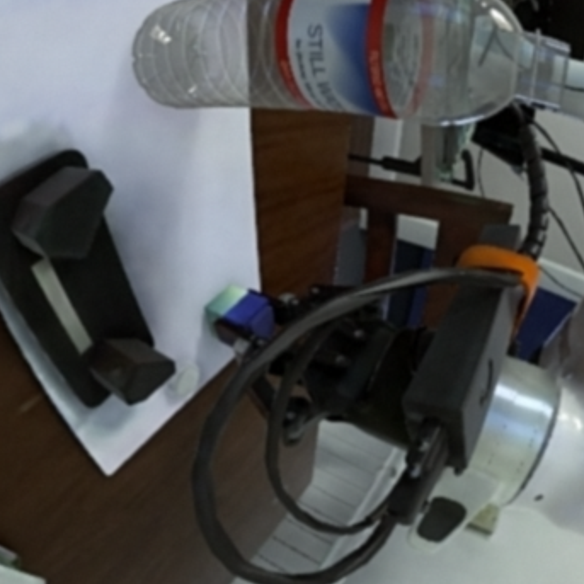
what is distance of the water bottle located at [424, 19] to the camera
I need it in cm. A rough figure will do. Roughly 9 centimetres.
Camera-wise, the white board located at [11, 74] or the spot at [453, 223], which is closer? The white board located at [11, 74] is closest.
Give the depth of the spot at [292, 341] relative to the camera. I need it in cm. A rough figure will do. 10 centimetres or so.
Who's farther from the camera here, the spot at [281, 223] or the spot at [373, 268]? the spot at [373, 268]
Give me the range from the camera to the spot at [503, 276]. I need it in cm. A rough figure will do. Close to 14 centimetres.
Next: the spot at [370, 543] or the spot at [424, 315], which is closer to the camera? the spot at [370, 543]
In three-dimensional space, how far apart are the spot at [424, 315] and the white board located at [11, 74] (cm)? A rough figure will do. Roughly 56 centimetres in a straight line.
